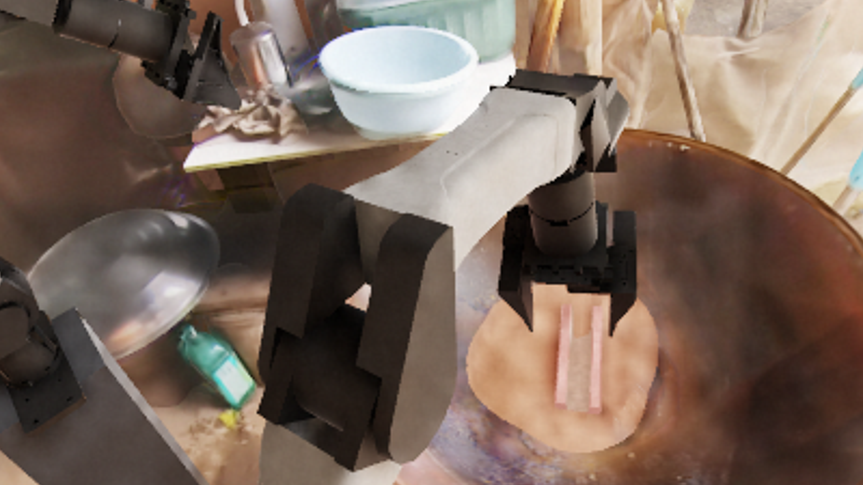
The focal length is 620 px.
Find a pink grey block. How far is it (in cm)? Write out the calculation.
Position in the image: (572, 391)
Endpoints: (558, 358), (601, 358)
Apparent span = 601 - 558 = 43 px
Real span ≈ 4.5 cm
Depth = focal length * real span / apparent span = 620 * 4.5 / 43 = 64.9 cm
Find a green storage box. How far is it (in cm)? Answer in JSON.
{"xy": [480, 22], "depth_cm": 110.8}
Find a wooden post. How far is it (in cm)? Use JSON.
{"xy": [577, 46], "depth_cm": 115.2}
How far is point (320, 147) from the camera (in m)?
1.03
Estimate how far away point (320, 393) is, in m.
0.31
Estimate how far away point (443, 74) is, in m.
1.10
